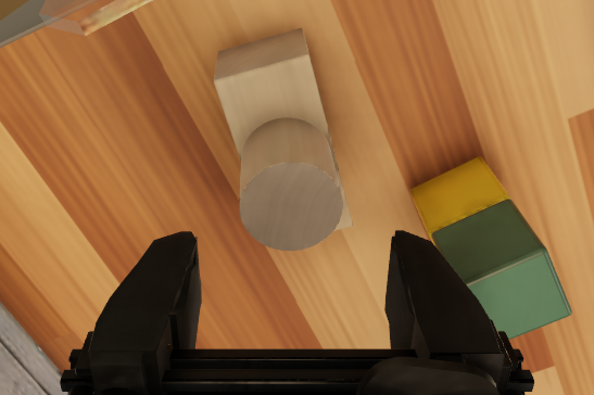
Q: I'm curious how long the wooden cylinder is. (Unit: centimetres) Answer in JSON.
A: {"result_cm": 3.9}
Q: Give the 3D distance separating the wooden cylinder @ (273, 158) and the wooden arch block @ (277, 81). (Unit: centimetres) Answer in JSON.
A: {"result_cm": 2.9}
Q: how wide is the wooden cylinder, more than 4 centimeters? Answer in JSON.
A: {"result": false}
